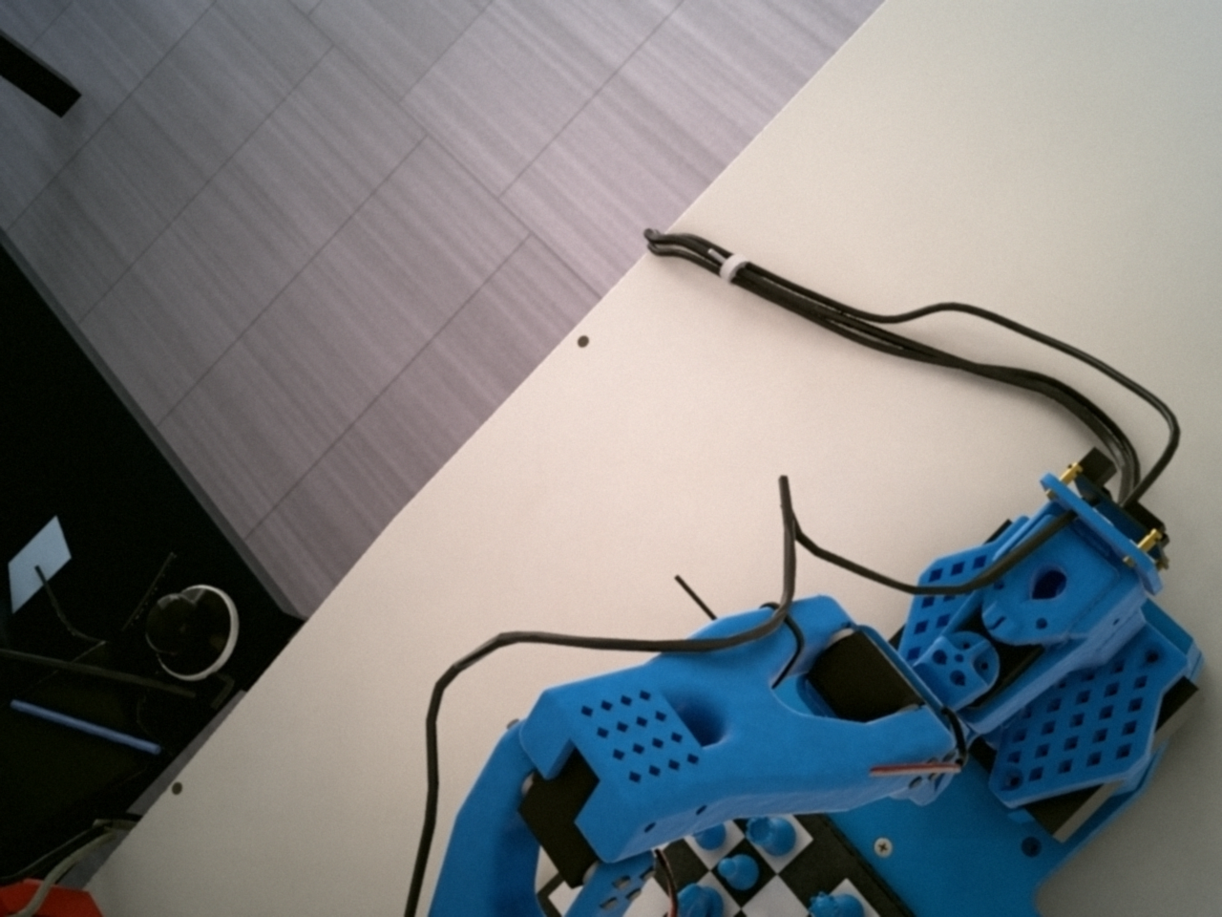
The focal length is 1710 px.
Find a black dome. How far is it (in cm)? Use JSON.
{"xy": [191, 622], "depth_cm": 89.9}
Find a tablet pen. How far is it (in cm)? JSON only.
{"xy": [85, 727], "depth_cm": 92.6}
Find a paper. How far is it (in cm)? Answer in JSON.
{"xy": [50, 557], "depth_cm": 98.7}
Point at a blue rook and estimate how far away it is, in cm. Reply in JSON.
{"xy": [782, 837], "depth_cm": 72.3}
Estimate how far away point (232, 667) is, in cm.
91.8
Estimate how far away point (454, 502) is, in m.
0.876
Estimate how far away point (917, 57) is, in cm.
84.6
